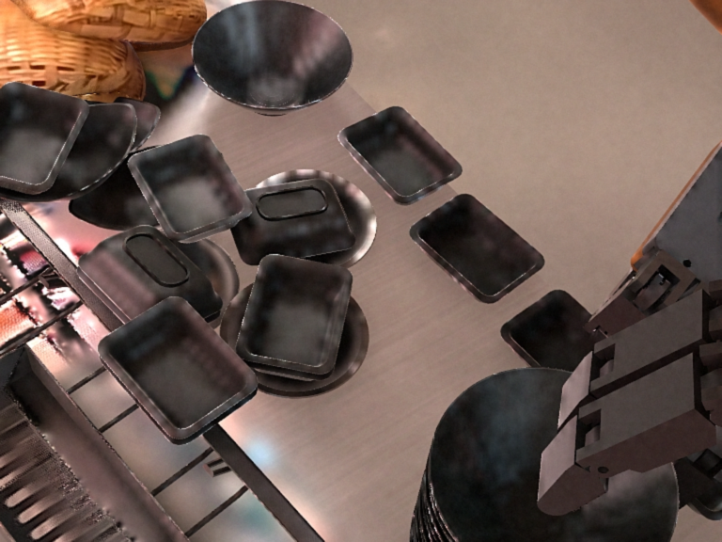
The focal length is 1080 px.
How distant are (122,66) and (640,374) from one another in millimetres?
618

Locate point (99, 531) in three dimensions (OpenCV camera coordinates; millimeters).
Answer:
(-165, 164, 682)

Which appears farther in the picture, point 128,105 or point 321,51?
point 321,51

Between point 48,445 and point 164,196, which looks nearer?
point 48,445

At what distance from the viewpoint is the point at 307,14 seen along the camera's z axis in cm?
94.9

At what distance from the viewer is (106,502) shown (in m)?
0.693

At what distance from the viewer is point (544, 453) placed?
41.9cm

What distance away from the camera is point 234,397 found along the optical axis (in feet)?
2.235

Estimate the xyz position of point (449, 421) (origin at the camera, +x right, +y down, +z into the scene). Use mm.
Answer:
(49, 84, 601)

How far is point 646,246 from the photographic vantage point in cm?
63.7

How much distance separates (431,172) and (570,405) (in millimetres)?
495

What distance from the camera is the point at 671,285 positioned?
626mm

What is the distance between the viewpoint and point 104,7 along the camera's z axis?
0.872 metres

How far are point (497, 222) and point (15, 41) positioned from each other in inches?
16.09

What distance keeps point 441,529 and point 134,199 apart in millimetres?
406

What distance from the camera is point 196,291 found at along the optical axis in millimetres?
748

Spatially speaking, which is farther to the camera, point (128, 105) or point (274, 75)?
point (274, 75)

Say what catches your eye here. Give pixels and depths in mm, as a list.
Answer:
- metal dish rack [290,517]: 674 mm
- black bowl [302,51]: 955 mm
